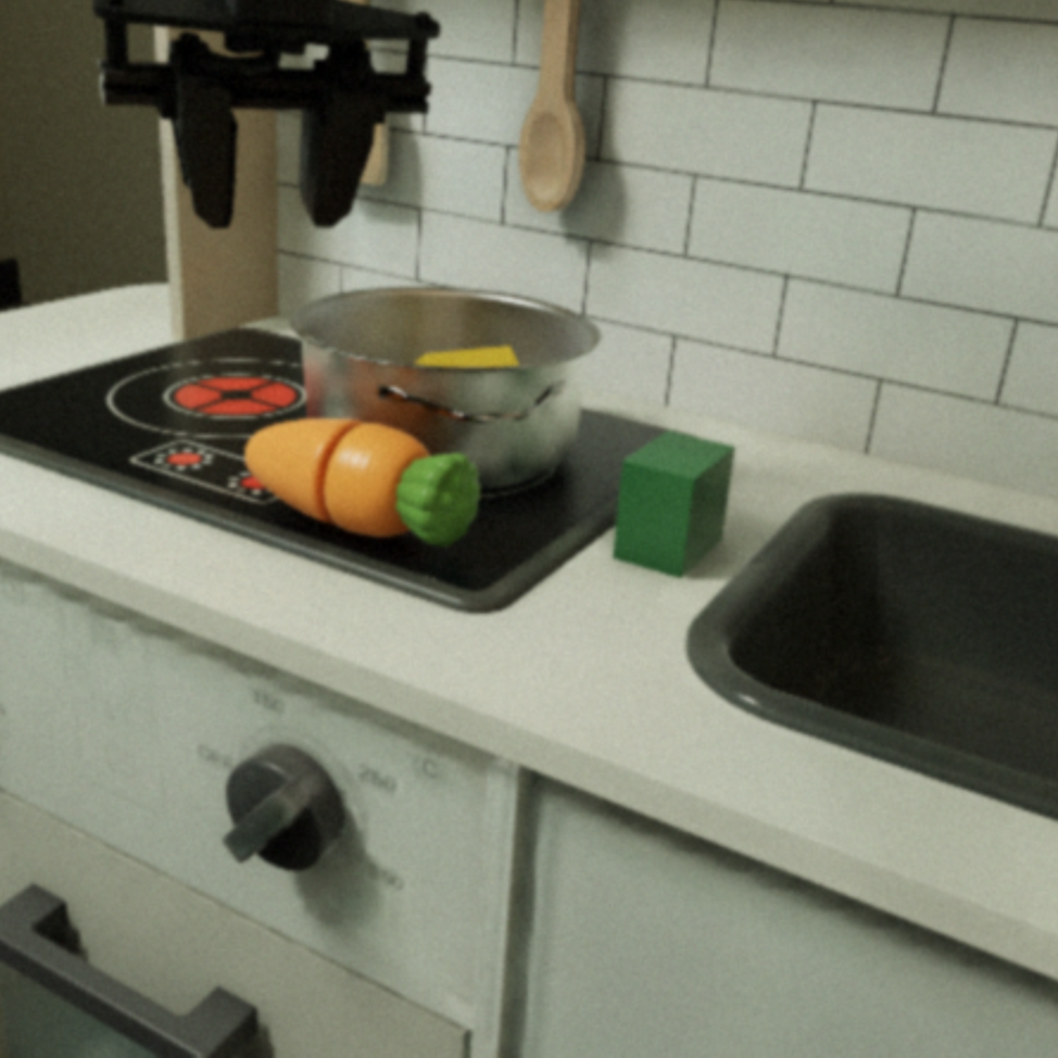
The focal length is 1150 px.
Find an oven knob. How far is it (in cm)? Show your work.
Pixel: (267, 795)
Edge pixels: (282, 867), (288, 744)
Size in pixels = √((288 - 282)² + (867 - 744)²) = 123 px
Physical size ≈ 4.0 cm
Depth = focal length · physical size / size in pixels = 1150 · 4.0 / 123 = 37.4 cm
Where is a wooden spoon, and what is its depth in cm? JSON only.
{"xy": [557, 181], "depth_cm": 52.5}
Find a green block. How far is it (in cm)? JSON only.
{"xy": [681, 483], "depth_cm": 37.8}
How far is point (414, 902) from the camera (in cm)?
36.0
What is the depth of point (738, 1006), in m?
0.31
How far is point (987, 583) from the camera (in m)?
0.44
